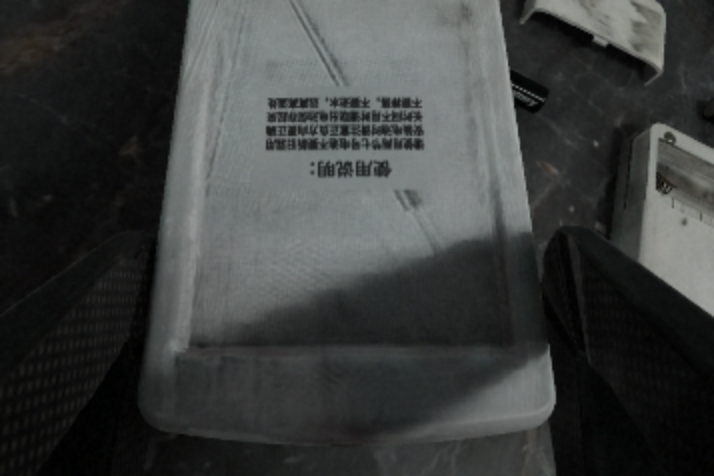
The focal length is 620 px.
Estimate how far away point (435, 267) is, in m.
0.09
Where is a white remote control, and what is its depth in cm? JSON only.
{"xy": [413, 293], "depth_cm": 8.3}
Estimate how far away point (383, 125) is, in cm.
9.3
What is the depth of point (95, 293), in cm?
6.6
